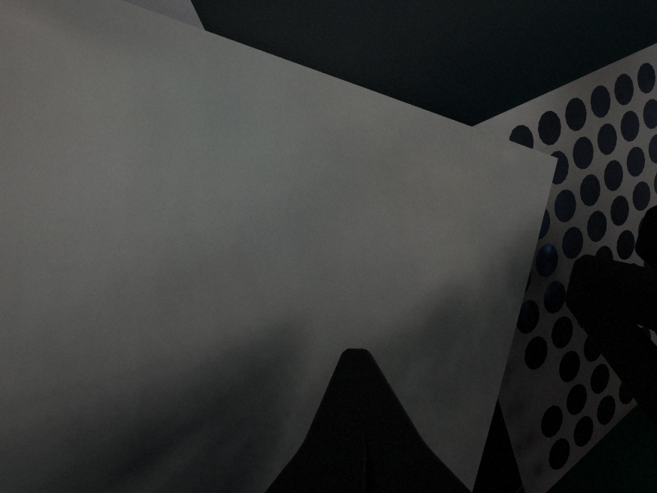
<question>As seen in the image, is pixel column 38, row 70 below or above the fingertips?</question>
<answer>Above</answer>
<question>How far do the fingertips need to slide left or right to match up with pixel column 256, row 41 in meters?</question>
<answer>Left 0.020 m</answer>
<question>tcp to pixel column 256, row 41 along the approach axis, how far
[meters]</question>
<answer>About 0.044 m</answer>
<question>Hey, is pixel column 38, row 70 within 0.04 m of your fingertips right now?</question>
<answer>Nope</answer>
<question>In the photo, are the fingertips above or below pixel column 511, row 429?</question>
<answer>Above</answer>
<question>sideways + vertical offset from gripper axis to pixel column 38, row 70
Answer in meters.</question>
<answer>Left 0.054 m; up 0.053 m</answer>
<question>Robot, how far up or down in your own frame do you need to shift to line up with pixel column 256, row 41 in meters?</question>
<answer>Up 0.052 m</answer>
